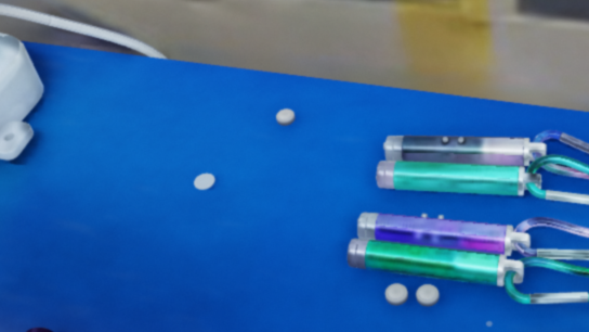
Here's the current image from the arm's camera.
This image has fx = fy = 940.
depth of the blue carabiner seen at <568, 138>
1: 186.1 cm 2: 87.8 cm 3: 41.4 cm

3

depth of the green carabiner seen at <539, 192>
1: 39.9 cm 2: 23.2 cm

1

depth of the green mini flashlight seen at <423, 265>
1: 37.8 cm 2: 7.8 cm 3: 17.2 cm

1

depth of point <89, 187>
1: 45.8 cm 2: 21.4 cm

1

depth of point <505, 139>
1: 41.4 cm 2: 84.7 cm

1

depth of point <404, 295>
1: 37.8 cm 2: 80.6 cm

1

